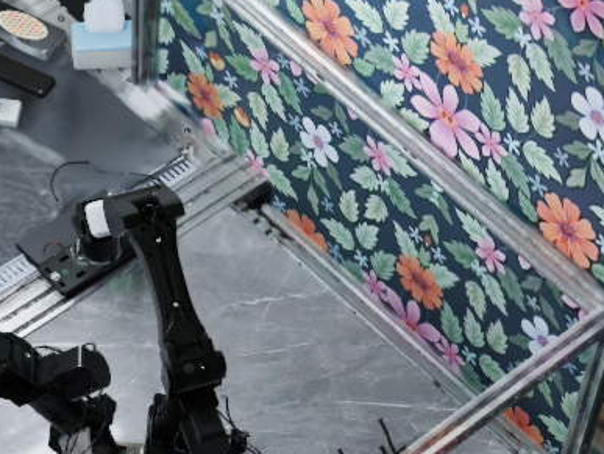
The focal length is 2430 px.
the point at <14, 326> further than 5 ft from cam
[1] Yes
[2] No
1
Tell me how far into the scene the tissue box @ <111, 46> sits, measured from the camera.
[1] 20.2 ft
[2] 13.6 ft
2
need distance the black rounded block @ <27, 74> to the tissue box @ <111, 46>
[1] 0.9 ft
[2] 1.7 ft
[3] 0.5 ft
3
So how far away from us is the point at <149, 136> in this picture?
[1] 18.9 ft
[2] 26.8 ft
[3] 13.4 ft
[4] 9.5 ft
3
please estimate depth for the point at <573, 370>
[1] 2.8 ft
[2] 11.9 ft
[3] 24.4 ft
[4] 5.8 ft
2
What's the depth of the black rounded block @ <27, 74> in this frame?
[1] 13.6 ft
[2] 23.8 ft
1
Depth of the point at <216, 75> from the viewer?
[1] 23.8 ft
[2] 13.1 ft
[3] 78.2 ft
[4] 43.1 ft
2
